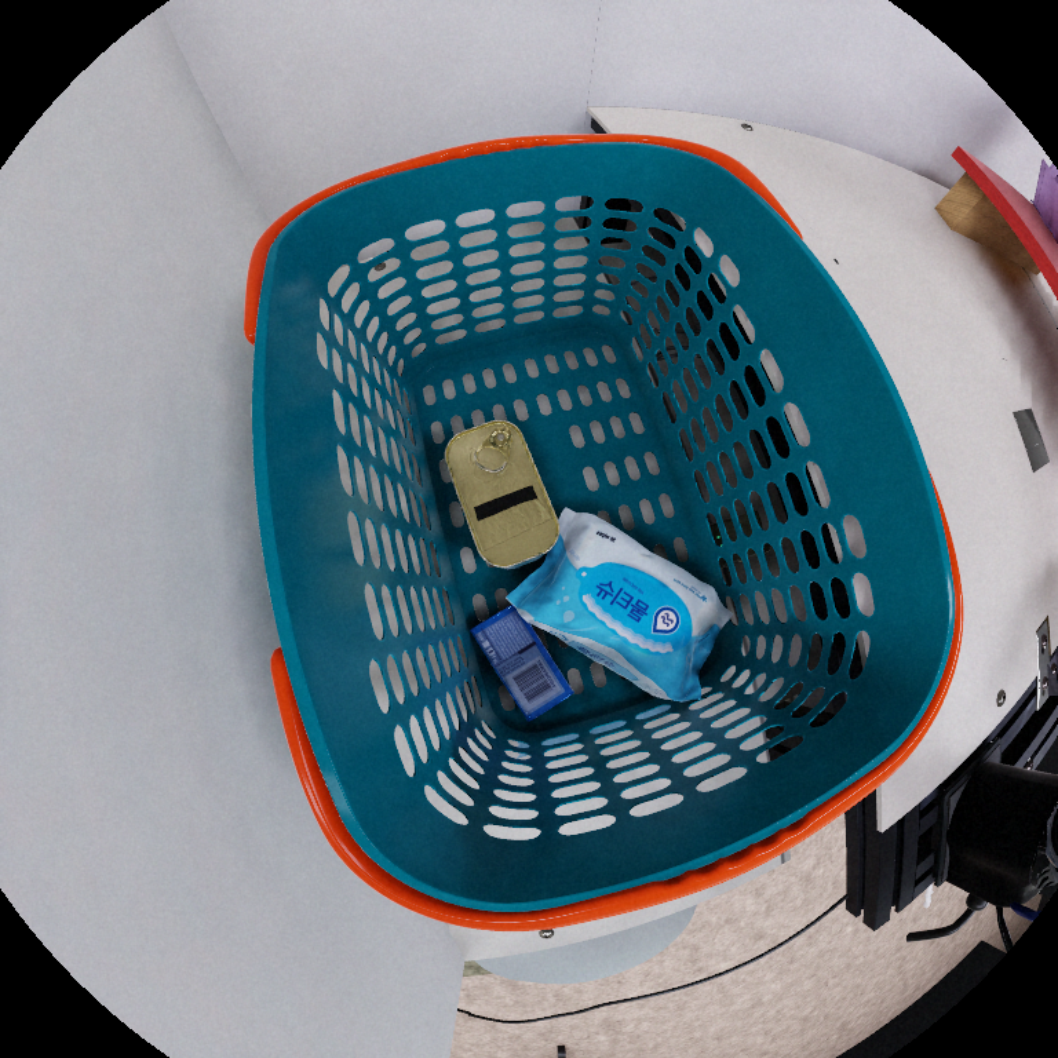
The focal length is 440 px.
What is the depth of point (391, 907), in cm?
20.9
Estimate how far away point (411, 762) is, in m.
0.302
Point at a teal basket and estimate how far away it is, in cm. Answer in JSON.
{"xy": [321, 579], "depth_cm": 14.8}
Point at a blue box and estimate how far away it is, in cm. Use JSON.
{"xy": [544, 678], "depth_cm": 29.8}
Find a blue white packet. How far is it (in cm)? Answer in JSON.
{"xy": [588, 591], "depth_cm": 27.5}
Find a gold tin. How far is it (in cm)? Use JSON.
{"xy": [503, 542], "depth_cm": 28.7}
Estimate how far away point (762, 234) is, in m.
0.174
